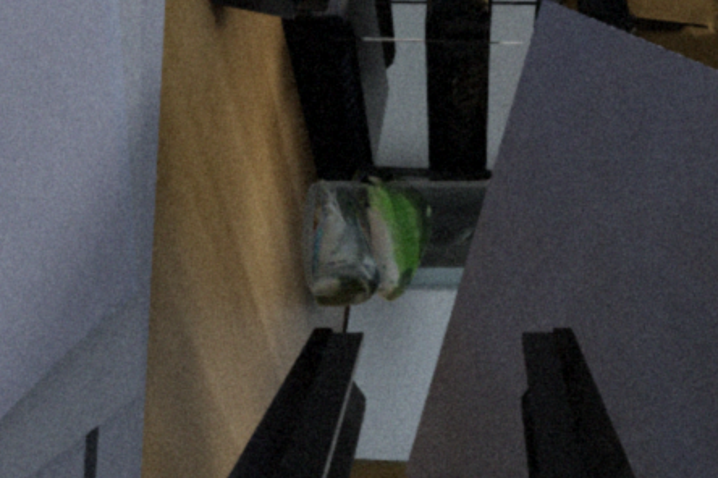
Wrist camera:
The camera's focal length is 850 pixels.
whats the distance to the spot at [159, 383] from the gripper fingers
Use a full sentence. The gap from the gripper tips to the spot at [159, 383] is around 245 millimetres.
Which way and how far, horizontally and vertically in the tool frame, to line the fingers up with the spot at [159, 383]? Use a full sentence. The alignment correction needed for the spot at [159, 383] in the gripper's frame is 140 millimetres left and 98 millimetres down.
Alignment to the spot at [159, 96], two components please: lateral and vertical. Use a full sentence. Lining up the fingers on the spot at [159, 96] means moving them 137 millimetres left and 35 millimetres up.
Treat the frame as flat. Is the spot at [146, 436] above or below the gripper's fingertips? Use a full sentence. In the frame, the spot at [146, 436] is below the gripper's fingertips.
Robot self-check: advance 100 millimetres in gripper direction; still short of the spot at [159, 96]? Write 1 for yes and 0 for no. 1
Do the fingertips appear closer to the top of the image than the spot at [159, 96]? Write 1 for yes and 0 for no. 0.
